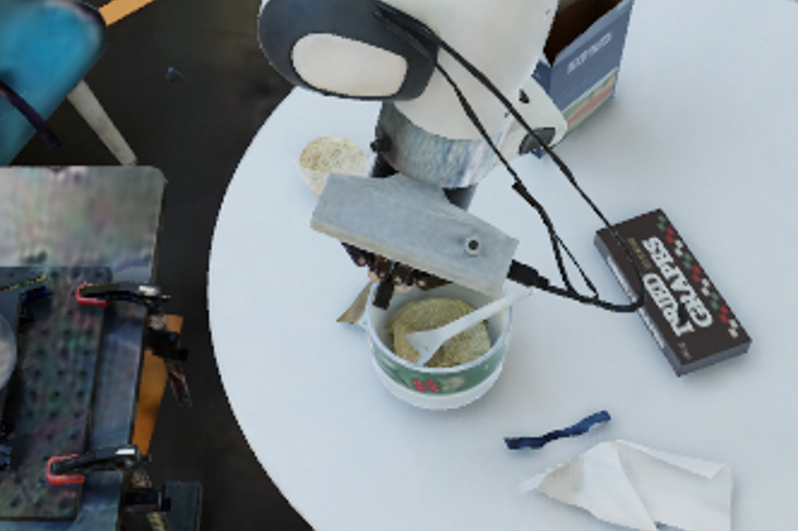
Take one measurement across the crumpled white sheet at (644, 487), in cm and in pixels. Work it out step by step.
Physical size ~ 14.0 cm
Endpoints: (553, 466), (730, 508)
Apparent size = sqrt((730 - 553)**2 + (508 - 466)**2) = 182 px
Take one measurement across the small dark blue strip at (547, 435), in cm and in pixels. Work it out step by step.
Physical size ~ 9.2 cm
Endpoints: (507, 447), (610, 418)
Apparent size = sqrt((610 - 507)**2 + (447 - 418)**2) = 107 px
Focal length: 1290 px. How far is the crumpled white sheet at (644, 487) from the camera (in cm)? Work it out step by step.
Depth = focal length * physical size / apparent size = 1290 * 14.0 / 182 = 99.2 cm
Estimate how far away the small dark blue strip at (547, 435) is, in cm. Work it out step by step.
Depth = focal length * physical size / apparent size = 1290 * 9.2 / 107 = 110.9 cm
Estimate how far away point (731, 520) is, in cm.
102.7
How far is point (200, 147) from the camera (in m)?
2.701
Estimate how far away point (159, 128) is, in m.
2.746
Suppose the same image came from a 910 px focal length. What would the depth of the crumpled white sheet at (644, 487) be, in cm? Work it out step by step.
Depth = focal length * physical size / apparent size = 910 * 14.0 / 182 = 70.0 cm
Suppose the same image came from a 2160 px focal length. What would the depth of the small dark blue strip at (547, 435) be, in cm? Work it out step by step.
Depth = focal length * physical size / apparent size = 2160 * 9.2 / 107 = 185.7 cm
